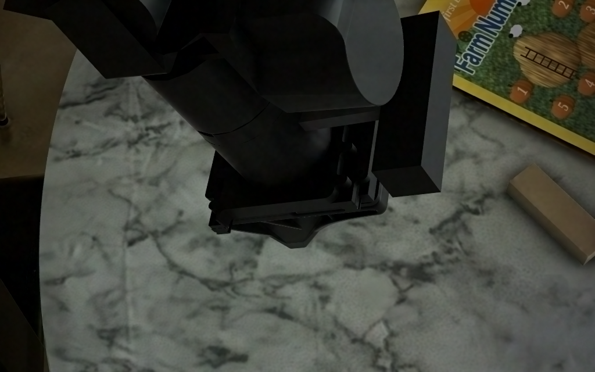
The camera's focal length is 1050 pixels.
- the wooden block seen at (577, 231) ↔ pixel (487, 127) distance: 4.2 in
- pixel (251, 333) depth (from camera): 27.4 in
- spatial distance pixel (369, 223) to pixel (6, 328): 24.2 in
- estimated depth of the wooden block seen at (577, 231): 28.1 in
